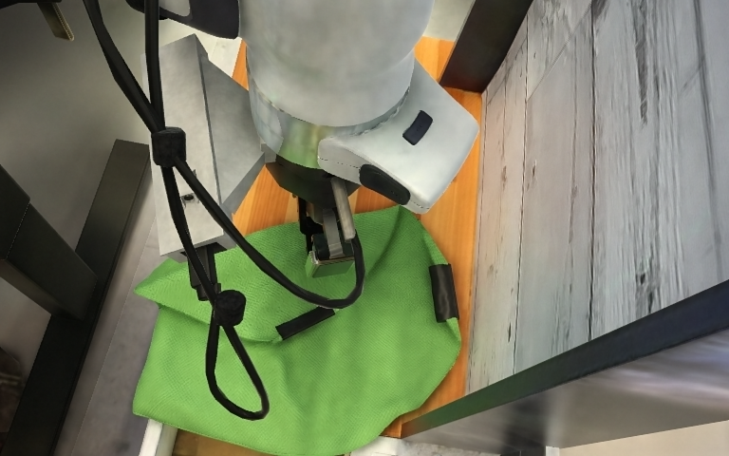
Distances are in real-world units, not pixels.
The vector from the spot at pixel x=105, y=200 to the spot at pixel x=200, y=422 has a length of seven hundred forty-eight millimetres.
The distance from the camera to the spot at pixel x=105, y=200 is one thousand one hundred fourteen millimetres.
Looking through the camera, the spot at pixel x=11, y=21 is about one thousand two hundred eighty-two millimetres away.
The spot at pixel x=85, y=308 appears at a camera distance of one thousand twenty-six millimetres.
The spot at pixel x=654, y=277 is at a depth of two hundred forty-six millimetres.
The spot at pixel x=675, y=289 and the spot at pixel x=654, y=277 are seventeen millimetres apart.
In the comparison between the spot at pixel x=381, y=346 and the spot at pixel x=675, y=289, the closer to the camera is the spot at pixel x=675, y=289.
